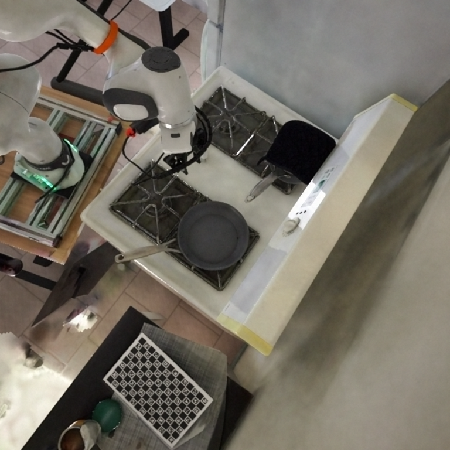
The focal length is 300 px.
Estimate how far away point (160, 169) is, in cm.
101.2
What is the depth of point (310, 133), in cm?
88.5
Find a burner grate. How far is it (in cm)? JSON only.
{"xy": [153, 180], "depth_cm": 95.9}
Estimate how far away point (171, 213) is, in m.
0.991
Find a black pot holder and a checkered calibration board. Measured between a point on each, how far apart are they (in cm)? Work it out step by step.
Black pot holder: pixel (298, 140), depth ≈ 88.8 cm
Checkered calibration board: pixel (160, 404), depth ≈ 92.9 cm
Difference in the image plane ≈ 89.9 cm
Depth difference = 92.9 − 88.8 = 4.1 cm
Distance = √(difference in the image plane² + depth difference²) = √(89.9² + 4.1²) = 90.0 cm
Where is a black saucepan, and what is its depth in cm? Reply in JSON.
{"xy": [290, 177], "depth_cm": 93.4}
